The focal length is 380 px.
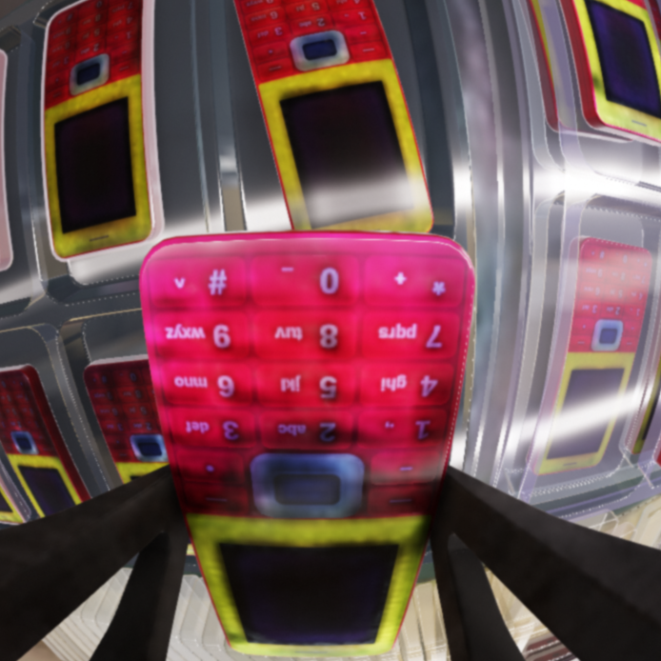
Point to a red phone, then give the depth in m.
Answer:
(289,542), 0.068 m

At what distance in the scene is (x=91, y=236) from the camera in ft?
0.42

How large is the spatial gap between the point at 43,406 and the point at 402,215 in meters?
0.20

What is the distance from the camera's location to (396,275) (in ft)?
0.17

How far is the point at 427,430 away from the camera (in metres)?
0.06

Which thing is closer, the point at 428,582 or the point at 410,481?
the point at 410,481

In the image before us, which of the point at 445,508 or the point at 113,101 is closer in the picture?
the point at 445,508

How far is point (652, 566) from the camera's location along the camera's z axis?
0.072 feet

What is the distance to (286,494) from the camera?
6.3 cm

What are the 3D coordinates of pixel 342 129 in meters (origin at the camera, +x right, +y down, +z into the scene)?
(0.005, -0.072, 0.120)

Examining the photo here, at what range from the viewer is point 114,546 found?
0.131 feet

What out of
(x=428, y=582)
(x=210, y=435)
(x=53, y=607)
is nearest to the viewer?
(x=53, y=607)

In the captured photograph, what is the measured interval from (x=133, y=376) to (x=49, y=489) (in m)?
0.11

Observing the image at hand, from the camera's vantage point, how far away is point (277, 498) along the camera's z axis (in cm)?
6.3

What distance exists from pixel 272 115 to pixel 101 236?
8.1 cm

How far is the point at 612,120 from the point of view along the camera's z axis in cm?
10.0

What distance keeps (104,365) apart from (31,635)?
0.469 feet

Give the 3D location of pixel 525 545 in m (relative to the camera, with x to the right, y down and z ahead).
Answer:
(0.024, 0.026, 0.036)
